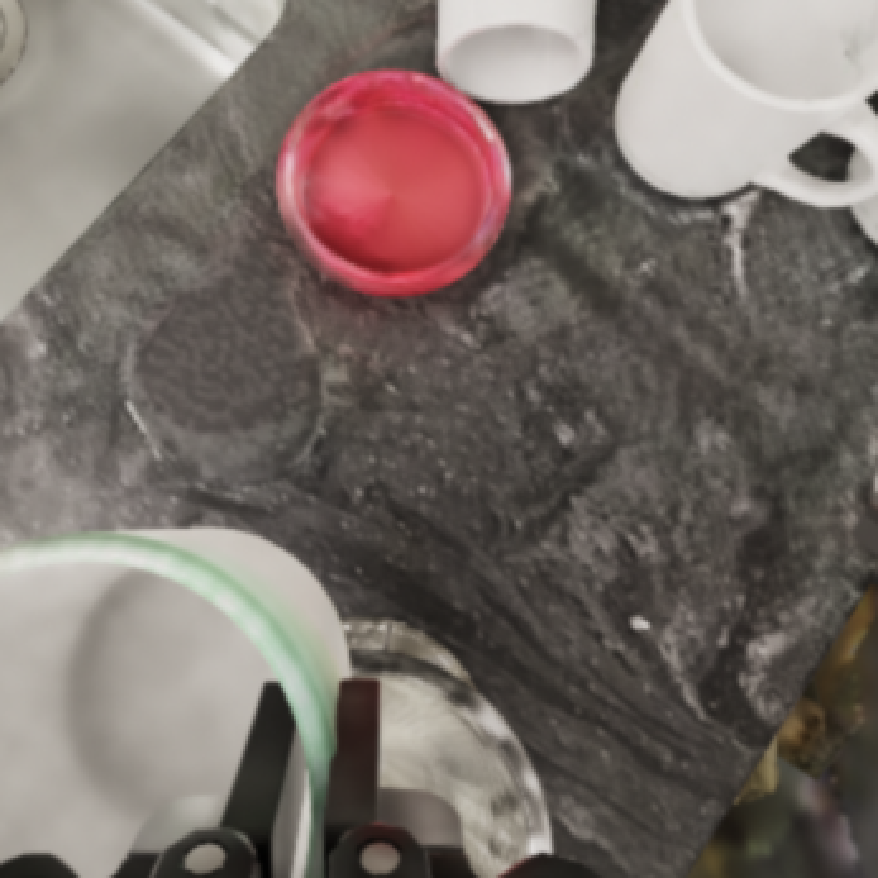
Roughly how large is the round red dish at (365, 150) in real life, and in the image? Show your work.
Physical size ~ 10.1 cm
Edge pixels: (275, 183), (511, 183)
Size in pixels = 511 - 275 = 236 px
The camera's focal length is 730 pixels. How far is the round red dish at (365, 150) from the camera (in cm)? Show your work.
Distance = focal length * physical size / size in pixels = 730 * 10.1 / 236 = 31.2 cm
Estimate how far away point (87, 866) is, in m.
0.15
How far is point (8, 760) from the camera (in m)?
0.15
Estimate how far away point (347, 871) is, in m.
0.08
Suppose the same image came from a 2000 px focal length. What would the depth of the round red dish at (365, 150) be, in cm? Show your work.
Distance = focal length * physical size / size in pixels = 2000 * 10.1 / 236 = 85.6 cm
